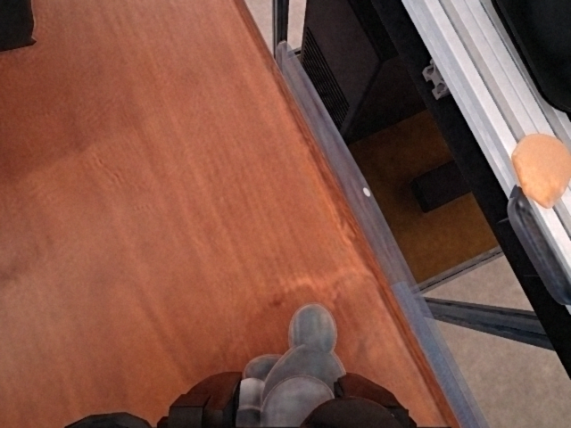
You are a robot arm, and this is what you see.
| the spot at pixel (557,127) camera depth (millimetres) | 205 |
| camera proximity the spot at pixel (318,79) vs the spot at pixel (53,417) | spot at pixel (53,417) |
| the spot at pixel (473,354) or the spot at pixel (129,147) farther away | spot at pixel (473,354) |
